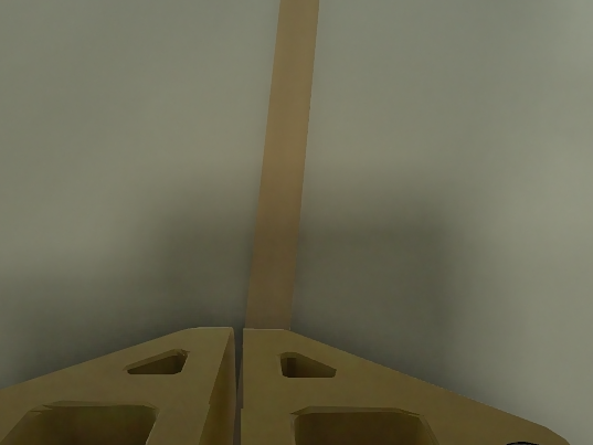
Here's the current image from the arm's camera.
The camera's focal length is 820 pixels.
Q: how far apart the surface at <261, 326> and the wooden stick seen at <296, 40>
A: About 1.6 in.
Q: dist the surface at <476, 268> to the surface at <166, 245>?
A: That's roughly 1.5 in.
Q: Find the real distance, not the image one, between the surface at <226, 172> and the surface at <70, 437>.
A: It's about 1.8 in.
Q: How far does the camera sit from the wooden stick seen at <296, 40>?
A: Roughly 4.4 in from the viewpoint.
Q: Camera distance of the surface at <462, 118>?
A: Its depth is about 4.3 in.
